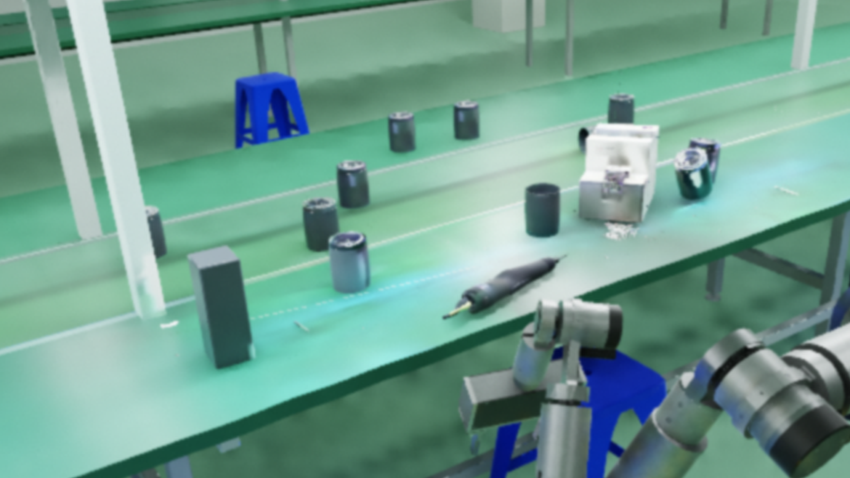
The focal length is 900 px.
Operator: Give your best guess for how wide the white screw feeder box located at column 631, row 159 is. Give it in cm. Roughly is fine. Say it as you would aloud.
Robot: Fifteen centimetres.
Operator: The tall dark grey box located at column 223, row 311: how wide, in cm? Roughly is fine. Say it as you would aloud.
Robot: Eight centimetres.
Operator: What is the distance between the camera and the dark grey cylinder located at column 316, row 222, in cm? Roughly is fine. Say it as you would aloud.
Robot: One hundred seventy-five centimetres.
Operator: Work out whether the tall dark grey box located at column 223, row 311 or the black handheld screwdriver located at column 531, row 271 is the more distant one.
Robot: The black handheld screwdriver.
